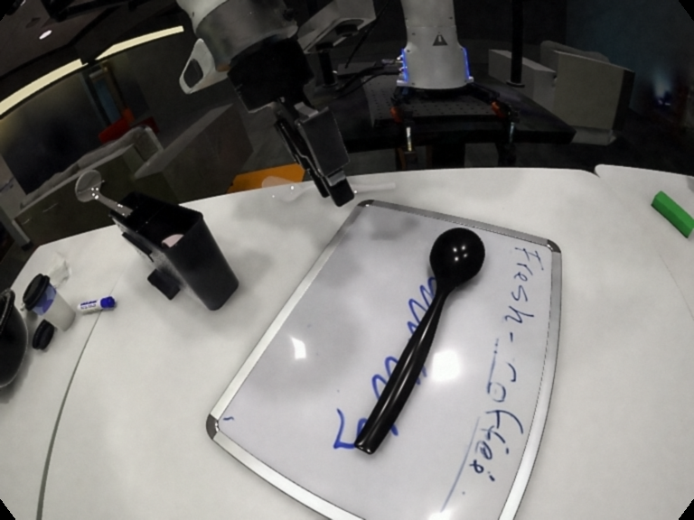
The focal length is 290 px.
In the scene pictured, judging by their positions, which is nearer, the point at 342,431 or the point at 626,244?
the point at 342,431

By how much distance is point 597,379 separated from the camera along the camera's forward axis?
19.3cm

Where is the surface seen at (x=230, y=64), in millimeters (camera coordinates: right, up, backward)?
(-105, 178, -207)

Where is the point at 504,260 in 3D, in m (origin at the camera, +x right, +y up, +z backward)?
(0.180, -0.001, -0.298)

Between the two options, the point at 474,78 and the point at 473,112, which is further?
the point at 474,78

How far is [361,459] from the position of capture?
19.4 cm

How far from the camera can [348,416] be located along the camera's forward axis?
0.221 metres

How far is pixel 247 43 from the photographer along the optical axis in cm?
18.1

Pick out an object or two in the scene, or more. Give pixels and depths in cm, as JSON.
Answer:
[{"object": "black spoon", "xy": [458, 268], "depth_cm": 29.5}, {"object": "crumpled whitish sheet", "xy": [60, 267], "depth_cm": 52.4}, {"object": "black lidded container", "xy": [26, 333], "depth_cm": 35.5}, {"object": "clear spoon", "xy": [279, 185], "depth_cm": 47.0}, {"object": "paper cup", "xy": [58, 311], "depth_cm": 33.7}]

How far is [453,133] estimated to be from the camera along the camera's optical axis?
0.481 meters

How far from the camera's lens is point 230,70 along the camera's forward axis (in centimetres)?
20.5

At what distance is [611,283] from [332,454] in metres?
0.369

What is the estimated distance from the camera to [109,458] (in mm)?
207

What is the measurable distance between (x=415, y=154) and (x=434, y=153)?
0.127 m

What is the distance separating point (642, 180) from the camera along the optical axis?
0.374m

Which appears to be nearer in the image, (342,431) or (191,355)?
(342,431)

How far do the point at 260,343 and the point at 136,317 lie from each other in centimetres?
23.8

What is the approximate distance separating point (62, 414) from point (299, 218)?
508 millimetres
